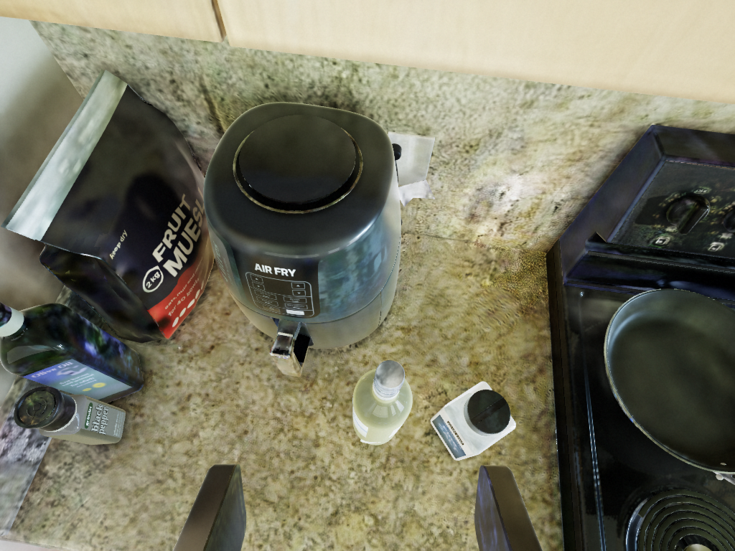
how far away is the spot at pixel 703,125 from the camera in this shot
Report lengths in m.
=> 0.541 m
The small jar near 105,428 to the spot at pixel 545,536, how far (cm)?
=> 66.6 cm
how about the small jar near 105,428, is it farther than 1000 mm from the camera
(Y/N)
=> N
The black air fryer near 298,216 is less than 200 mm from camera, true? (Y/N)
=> N
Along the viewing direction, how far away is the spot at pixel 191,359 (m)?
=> 0.725 m
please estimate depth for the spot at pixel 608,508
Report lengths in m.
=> 0.595 m
